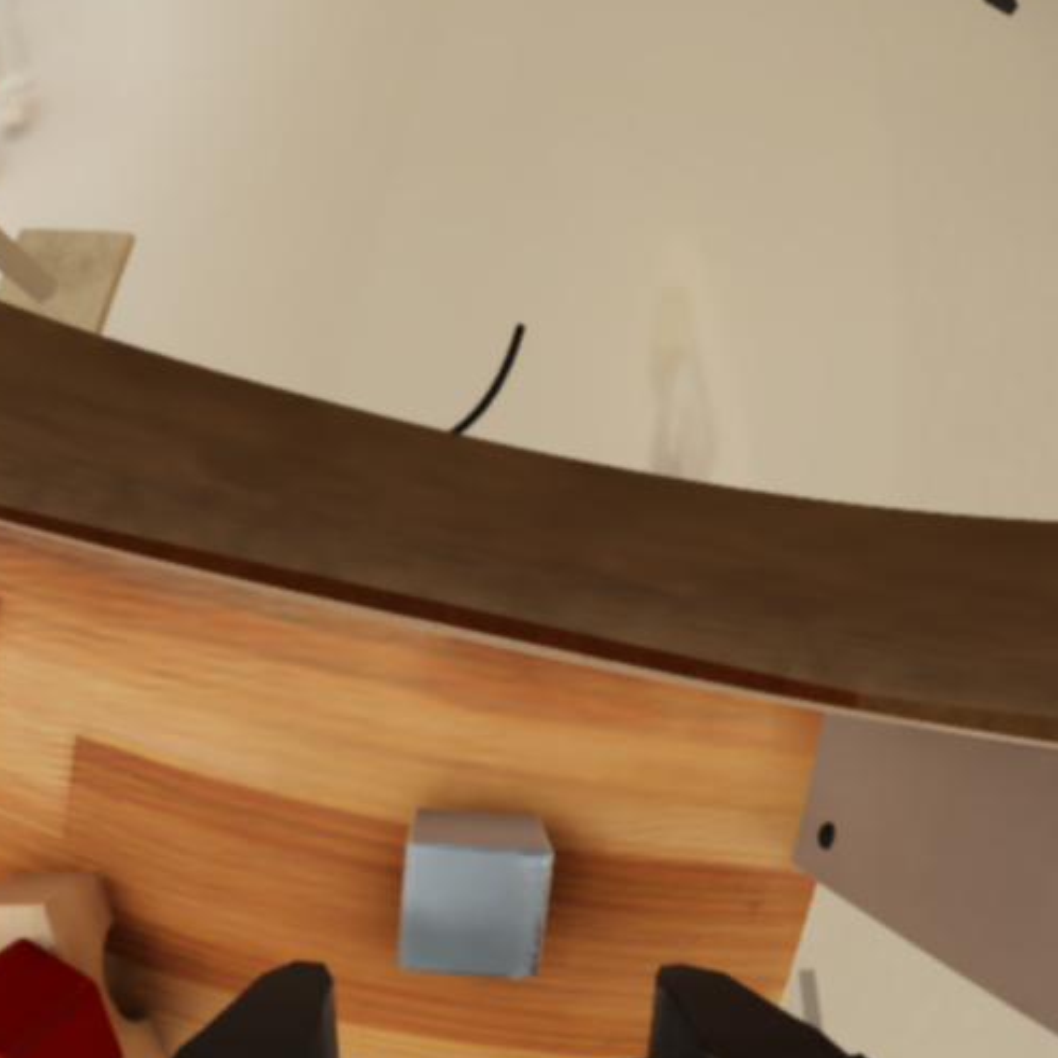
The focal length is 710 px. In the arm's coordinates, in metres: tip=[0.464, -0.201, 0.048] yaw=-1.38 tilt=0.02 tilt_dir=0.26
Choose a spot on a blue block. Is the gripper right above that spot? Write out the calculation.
Blue block: at (483, 895)
Where the gripper would land: (488, 957)
Error right in the image: about -0.001 m
Error up in the image: about 0.015 m
Image right, in the arm's axes = (cos(yaw), sin(yaw)) = (cos(-1.38), sin(-1.38)) = (0.190, -0.982)
Image up, in the arm's axes = (-sin(yaw), cos(yaw)) = (0.982, 0.190)
Move = error right * image right + error up * image up = -0.001 * (0.190, -0.982) + 0.015 * (0.982, 0.190) = (0.015, 0.004) m
New position = tip + move = (0.464, -0.201) + (0.015, 0.004) = (0.479, -0.197) m
Distance to move = sqrt(0.015^2 + 0.004^2) = 0.016 m
Lined up (within 0.02 m)? 0.016 < 0.02, so yes
